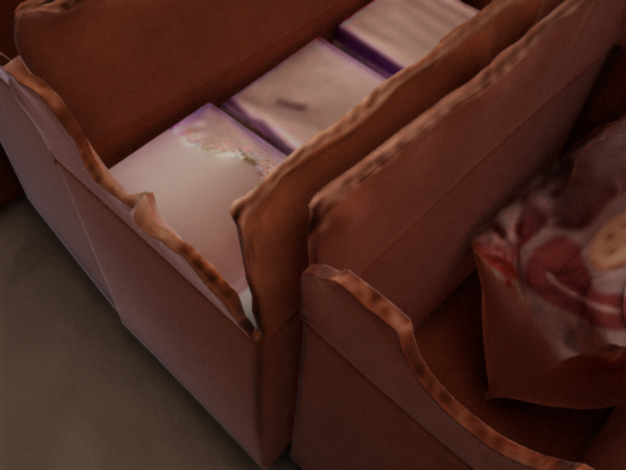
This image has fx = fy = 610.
distance from pixel (607, 308) to pixel (622, 222) (centimeters): 3.3
distance from pixel (546, 183) to pixel (295, 379) (centimeters): 17.0
distance from pixel (176, 124) to pixel (145, 445) (centimeters): 16.0
pixel (176, 124) depth (from camera) (centimeters): 25.2
distant one of pixel (607, 308), pixel (221, 463): pixel (221, 463)
